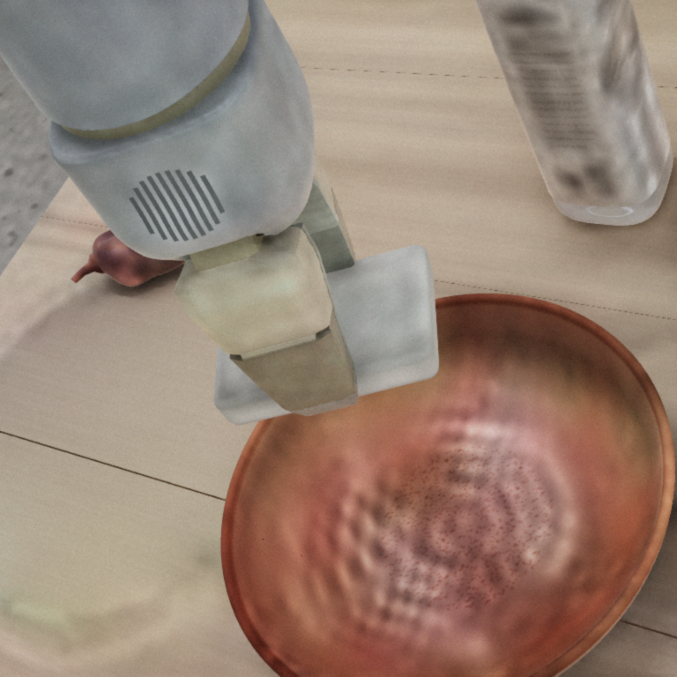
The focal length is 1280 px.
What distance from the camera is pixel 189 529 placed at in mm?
671

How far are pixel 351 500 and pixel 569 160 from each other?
203 mm

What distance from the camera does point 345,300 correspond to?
545 mm

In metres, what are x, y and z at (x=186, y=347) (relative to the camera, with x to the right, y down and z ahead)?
(-0.089, 0.005, 0.751)

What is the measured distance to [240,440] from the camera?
694 mm

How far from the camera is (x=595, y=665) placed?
0.55 metres

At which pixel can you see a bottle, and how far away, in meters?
[555, 56], 0.589 meters

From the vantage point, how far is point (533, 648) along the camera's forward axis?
1.781 ft

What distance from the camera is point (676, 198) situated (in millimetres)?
677

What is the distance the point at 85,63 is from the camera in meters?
0.39

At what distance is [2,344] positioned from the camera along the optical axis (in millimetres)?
817

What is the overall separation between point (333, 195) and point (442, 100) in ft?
0.93

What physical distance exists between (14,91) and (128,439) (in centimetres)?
125.3

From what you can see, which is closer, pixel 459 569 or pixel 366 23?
pixel 459 569

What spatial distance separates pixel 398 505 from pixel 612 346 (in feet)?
0.42

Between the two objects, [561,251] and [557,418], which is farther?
[561,251]

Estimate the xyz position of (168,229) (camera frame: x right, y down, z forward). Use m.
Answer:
(-0.057, -0.037, 0.430)

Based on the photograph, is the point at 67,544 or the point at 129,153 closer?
the point at 129,153
